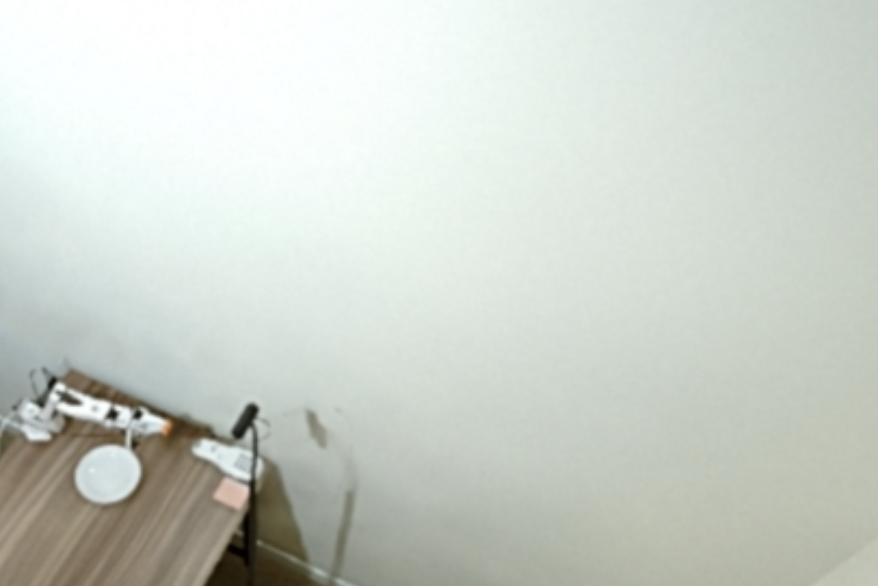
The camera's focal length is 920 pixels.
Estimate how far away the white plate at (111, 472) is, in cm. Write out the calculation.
Actual size ≈ 16.6 cm
Edges: (80, 488), (136, 460)
Size in pixels = √((136 - 80)² + (488 - 460)²) = 63 px
Distance from the camera = focal length · actual size / size in pixels = 920 · 16.6 / 63 = 242.4 cm
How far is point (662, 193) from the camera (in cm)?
139.6
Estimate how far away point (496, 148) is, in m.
1.468
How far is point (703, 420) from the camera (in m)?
1.737
